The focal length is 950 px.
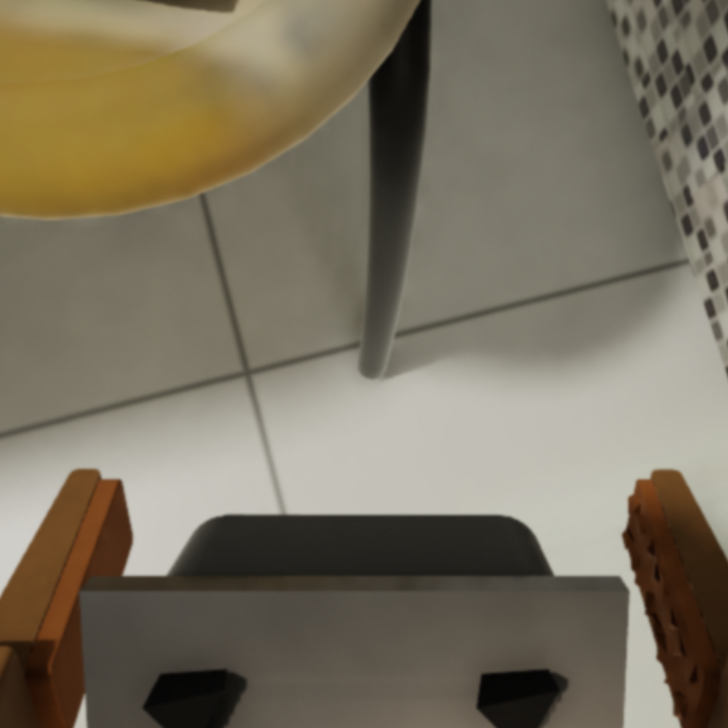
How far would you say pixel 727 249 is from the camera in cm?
68.4

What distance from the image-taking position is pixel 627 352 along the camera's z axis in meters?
0.735

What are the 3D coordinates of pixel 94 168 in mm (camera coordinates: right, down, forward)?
(-64, -46, 229)

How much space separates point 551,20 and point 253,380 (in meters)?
0.385

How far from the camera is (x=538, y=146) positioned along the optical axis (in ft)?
2.507

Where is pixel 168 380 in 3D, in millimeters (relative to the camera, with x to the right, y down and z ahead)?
(-145, 12, 714)

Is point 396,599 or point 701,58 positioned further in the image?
point 701,58

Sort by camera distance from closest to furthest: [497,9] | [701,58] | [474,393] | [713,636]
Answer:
[713,636], [701,58], [474,393], [497,9]

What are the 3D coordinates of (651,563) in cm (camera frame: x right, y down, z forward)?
(3.8, 2.7, 12.5)

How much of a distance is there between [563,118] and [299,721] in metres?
0.772

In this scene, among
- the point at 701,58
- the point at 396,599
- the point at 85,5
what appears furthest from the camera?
the point at 701,58

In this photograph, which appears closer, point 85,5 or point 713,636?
point 713,636

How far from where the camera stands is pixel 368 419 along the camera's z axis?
715mm

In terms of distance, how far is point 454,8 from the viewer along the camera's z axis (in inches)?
30.86

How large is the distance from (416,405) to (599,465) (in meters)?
0.146

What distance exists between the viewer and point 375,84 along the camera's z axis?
13.03 inches

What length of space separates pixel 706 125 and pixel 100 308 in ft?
1.512

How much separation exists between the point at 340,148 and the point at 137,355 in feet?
0.741

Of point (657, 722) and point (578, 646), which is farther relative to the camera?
point (657, 722)

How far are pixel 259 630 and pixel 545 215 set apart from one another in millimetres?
734

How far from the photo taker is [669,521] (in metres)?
0.125

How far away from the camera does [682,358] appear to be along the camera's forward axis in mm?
736

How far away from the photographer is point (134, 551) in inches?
27.12
